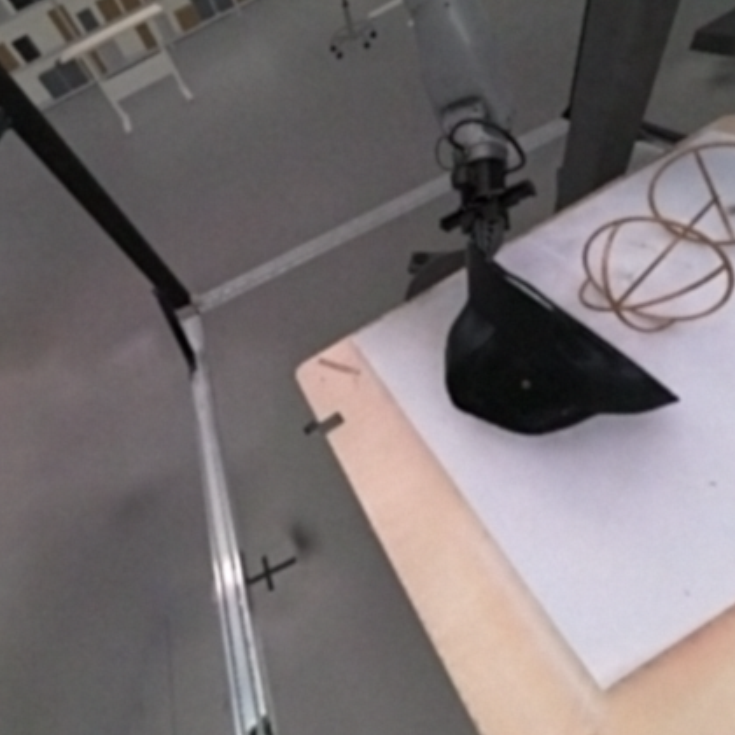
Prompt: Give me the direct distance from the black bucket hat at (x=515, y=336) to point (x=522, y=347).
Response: Around 1.3 centimeters, point to point.

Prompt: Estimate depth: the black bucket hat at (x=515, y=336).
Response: About 43.2 centimeters from the camera.

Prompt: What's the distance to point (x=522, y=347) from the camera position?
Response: Maybe 42.9 centimeters.

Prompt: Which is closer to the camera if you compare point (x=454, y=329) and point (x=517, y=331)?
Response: point (x=517, y=331)

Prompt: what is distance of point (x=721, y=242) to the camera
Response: It's roughly 64.2 centimeters from the lens.

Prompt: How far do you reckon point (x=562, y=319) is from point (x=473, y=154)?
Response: Somewhere around 35.1 centimeters.

